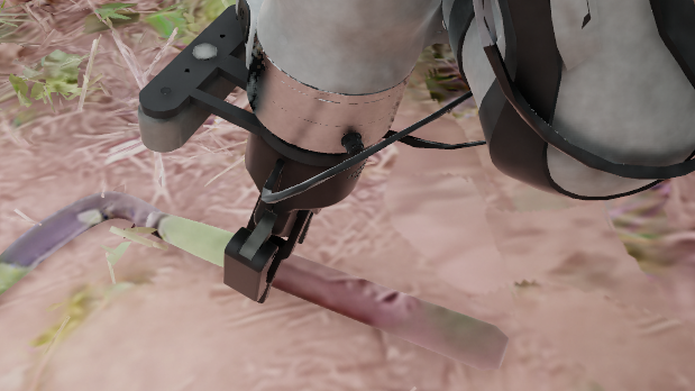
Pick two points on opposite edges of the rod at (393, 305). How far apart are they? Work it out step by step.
Physical span ≈ 3.0 cm
Edges: (383, 331), (399, 291)
Span in pixels = √((399 − 383)² + (331 − 291)²) = 43 px
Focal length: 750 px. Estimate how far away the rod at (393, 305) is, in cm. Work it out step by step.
Distance = focal length × physical span / span in pixels = 750 × 3.0 / 43 = 52.3 cm
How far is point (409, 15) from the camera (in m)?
0.343
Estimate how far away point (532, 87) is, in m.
0.283
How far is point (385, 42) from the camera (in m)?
0.356
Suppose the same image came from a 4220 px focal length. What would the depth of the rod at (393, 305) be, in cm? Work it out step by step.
Distance = focal length × physical span / span in pixels = 4220 × 3.0 / 43 = 294.4 cm
